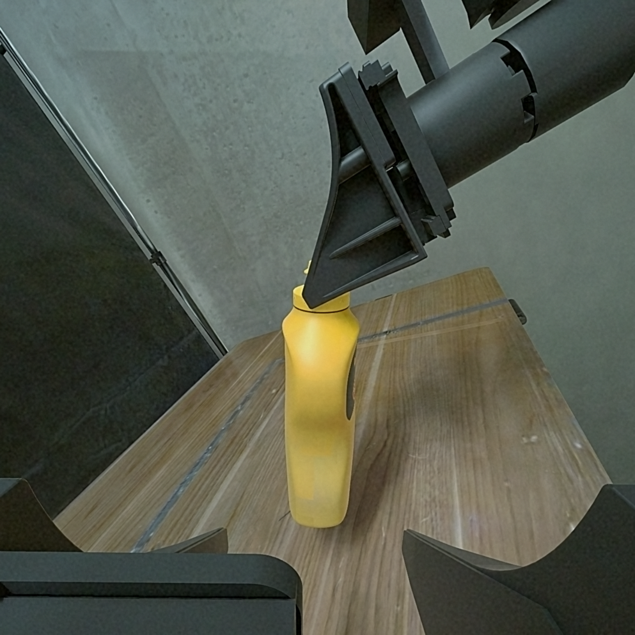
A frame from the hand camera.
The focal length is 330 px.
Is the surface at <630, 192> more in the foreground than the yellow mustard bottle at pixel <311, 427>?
no
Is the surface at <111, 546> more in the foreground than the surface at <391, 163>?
no
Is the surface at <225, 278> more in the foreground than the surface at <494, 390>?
no
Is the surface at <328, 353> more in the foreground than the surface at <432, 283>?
yes
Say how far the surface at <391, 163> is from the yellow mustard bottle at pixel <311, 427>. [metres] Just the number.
0.17
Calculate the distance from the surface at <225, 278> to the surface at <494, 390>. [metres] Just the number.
0.80
